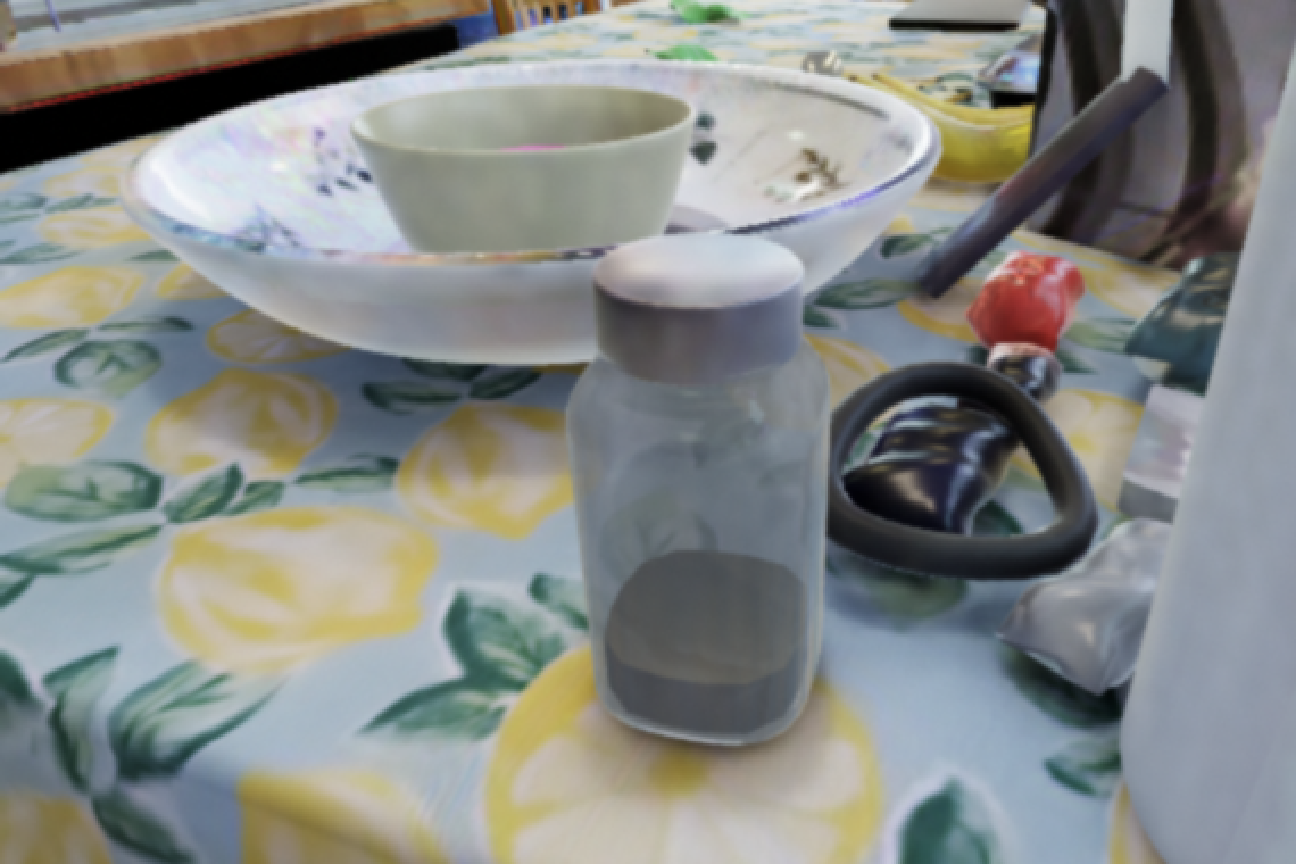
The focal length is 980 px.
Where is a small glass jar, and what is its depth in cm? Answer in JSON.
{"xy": [696, 505], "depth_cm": 18.4}
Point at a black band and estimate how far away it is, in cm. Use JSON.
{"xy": [1026, 412], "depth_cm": 29.5}
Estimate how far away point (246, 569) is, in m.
0.28
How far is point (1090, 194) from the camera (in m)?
0.48
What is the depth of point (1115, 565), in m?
0.24
